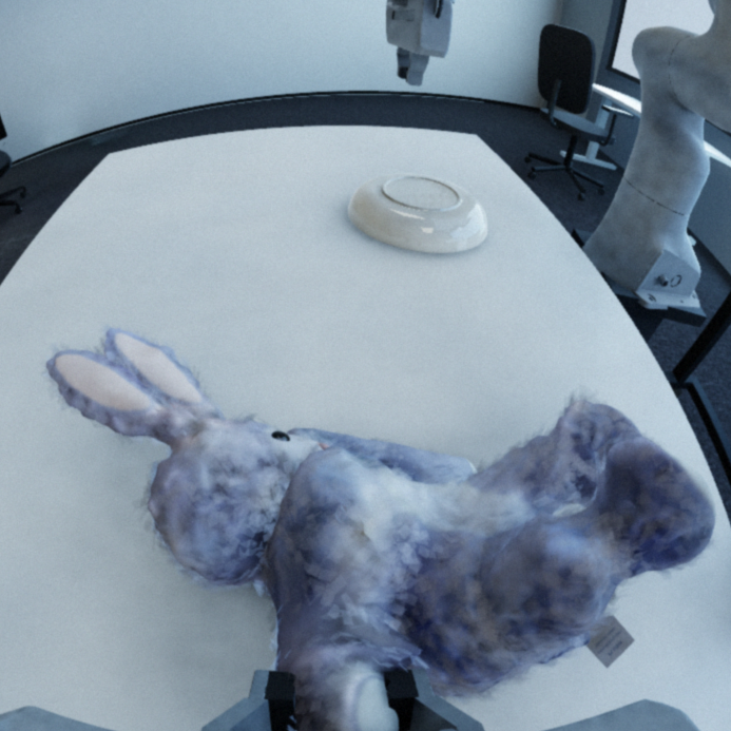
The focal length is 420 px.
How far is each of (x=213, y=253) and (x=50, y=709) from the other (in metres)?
0.455

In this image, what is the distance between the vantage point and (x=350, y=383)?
331mm

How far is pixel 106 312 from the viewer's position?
0.376 metres

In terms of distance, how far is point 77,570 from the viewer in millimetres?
210

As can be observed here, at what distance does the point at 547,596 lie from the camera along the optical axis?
0.372 ft

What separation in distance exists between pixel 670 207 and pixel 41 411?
2.443ft

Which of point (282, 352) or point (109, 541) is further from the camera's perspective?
point (282, 352)

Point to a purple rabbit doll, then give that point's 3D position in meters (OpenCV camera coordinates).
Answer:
(235, 497), at (-0.054, 0.055, 0.163)

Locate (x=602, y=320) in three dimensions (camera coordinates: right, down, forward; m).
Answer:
(0.265, -0.057, 0.420)

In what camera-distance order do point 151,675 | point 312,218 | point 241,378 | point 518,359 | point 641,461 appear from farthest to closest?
point 312,218 → point 518,359 → point 241,378 → point 151,675 → point 641,461

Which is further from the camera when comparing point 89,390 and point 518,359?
point 518,359

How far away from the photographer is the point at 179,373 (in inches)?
9.87

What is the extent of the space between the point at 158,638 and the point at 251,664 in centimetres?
6.0

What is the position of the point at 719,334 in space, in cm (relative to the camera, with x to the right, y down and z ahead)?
(119.5, -15.0, 107.1)

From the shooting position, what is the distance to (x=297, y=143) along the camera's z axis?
2.286 feet

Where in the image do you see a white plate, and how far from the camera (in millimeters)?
(372,211), 468 millimeters

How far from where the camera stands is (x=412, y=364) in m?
0.350

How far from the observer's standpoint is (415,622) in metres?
0.141

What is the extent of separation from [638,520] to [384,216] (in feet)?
1.354
